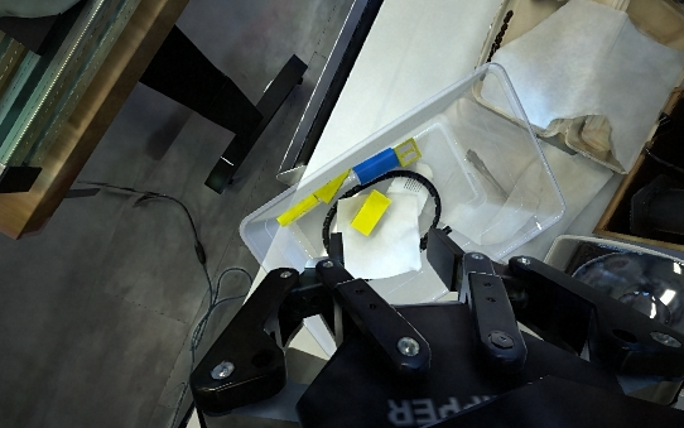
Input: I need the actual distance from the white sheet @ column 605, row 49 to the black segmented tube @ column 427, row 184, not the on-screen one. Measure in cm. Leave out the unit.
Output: 28.8
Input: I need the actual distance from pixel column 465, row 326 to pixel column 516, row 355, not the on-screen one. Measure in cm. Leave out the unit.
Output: 2.0
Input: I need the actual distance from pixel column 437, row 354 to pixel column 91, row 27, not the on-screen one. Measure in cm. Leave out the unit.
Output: 45.0
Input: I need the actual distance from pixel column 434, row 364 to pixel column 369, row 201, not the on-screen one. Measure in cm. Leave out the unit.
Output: 30.6
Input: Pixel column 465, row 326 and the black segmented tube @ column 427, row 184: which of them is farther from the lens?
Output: black segmented tube @ column 427, row 184
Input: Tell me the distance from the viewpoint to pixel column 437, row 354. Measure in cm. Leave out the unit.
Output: 7.4
